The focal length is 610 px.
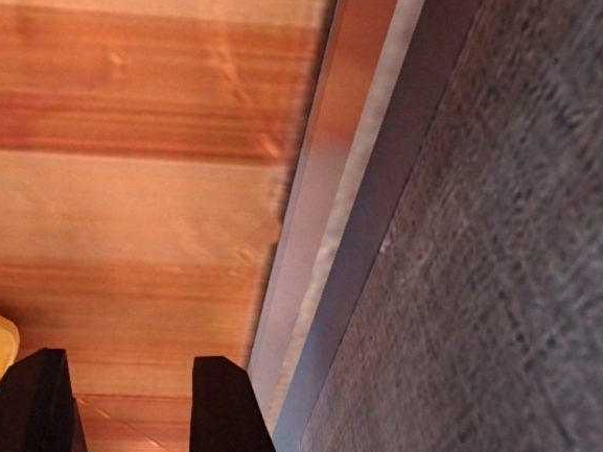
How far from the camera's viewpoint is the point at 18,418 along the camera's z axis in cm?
10.5

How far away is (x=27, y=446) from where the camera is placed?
10.0 centimetres

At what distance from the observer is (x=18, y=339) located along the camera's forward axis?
14.3 centimetres

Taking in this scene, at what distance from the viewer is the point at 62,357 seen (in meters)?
0.118

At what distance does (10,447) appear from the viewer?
0.325 feet

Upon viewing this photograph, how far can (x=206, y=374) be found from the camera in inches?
4.81

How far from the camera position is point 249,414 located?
0.113 metres

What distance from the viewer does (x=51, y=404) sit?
0.109 metres
